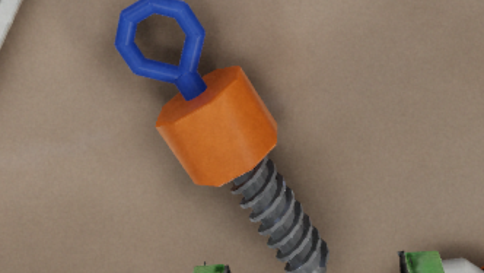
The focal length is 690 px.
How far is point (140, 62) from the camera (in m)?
0.182
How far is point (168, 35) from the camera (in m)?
0.196
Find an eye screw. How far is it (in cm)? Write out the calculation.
Position in the image: (204, 123)
Opposite edges: (184, 169), (269, 112)
Span in pixels = √((269 - 184)² + (169 - 112)²) = 102 px
True span ≈ 2.8 cm
Distance from the camera = focal length × true span / span in pixels = 690 × 2.8 / 102 = 18.9 cm
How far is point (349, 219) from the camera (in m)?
0.212
